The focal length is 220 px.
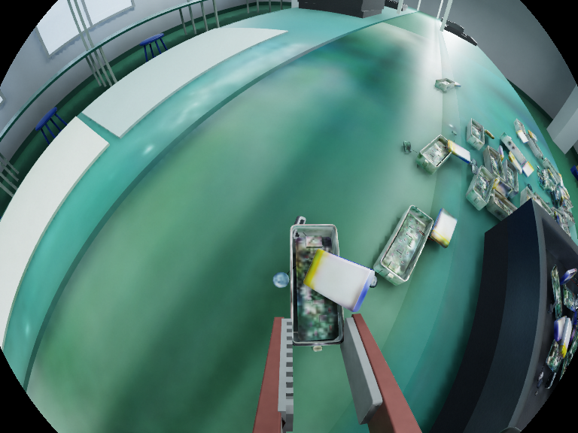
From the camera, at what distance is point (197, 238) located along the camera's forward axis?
0.521 ft

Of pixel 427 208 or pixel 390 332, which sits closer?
pixel 390 332

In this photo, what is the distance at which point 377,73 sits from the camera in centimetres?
29.8

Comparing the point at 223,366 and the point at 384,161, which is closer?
the point at 223,366

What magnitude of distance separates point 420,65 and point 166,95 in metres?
0.51

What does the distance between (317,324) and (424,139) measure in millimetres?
241

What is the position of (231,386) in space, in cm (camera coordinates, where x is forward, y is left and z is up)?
(10.8, 3.7, -11.1)

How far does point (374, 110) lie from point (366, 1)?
2.619ft

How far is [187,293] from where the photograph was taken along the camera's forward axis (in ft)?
0.45

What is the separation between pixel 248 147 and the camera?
0.20 metres

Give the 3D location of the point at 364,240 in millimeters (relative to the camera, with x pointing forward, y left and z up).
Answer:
(157, -57, -18)

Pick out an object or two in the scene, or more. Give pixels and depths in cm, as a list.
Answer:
- electronic component (315, 287): 8.9 cm
- assembly (415, 222): 15.4 cm
- open casing (479, 183): 16.9 cm

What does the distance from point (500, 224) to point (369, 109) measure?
19.9cm

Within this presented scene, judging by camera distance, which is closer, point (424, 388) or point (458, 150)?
point (424, 388)

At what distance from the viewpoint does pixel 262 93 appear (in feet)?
0.83

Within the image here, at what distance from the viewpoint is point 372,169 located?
0.624 feet

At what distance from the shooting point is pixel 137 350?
11.4cm

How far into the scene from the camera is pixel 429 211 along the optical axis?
169mm
